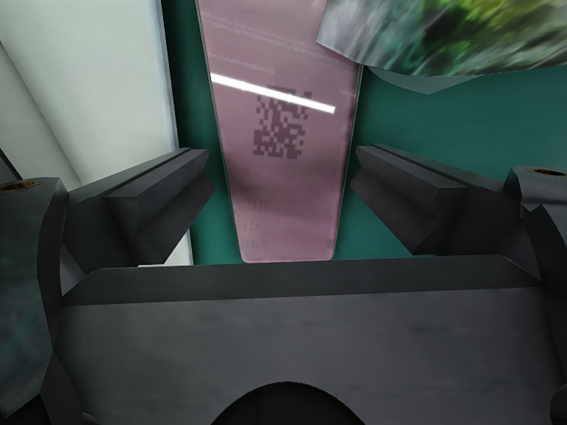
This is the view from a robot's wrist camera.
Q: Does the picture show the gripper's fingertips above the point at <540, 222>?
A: Yes.
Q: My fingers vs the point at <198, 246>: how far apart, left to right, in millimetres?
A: From here, 60 millimetres left.
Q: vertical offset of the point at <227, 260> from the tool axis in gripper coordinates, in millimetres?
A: It's 75 millimetres down in the gripper's frame.
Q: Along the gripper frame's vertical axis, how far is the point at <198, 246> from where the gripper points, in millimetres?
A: It's 61 millimetres down in the gripper's frame.
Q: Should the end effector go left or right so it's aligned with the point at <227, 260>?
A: left
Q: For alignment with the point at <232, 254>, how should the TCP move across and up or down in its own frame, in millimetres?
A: It's 38 millimetres left and 70 millimetres down.
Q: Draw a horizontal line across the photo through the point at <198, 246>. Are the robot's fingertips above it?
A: Yes.
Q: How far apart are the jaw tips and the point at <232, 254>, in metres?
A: I'd put it at 0.08 metres.
